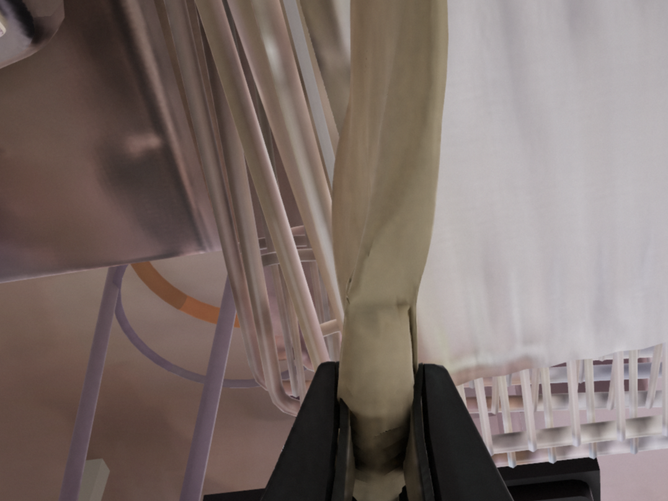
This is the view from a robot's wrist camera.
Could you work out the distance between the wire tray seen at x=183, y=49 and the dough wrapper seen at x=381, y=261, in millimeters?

Approximately 160 mm.

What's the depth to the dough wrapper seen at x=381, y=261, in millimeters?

The camera is 98 mm from the dough wrapper seen at x=381, y=261.

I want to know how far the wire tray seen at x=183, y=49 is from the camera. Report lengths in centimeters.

23.7 cm or so.

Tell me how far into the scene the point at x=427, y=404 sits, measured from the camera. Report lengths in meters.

The camera is 0.099 m from the point at x=427, y=404.

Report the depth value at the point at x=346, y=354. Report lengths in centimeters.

I'd say 9.8 cm.

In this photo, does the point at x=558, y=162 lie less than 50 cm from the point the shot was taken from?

Yes.

